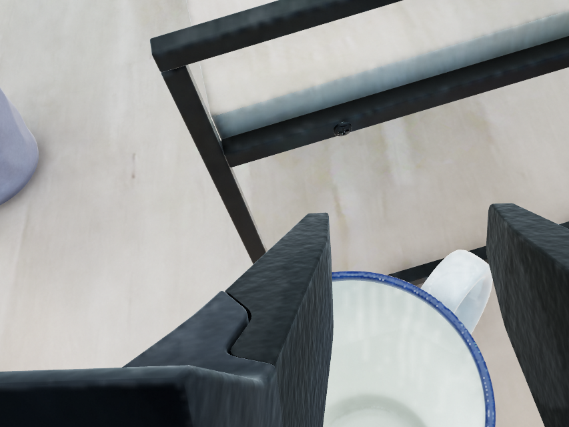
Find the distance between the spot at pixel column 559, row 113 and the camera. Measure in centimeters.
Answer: 36.0 centimeters.
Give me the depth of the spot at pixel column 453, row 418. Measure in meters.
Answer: 0.228 meters.
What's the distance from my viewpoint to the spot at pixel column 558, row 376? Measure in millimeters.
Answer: 82 millimeters.
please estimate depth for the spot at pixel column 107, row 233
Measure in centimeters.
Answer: 37.3 centimeters.
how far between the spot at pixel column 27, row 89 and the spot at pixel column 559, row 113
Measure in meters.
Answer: 0.357 meters.
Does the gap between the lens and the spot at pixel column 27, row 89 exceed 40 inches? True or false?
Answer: False.
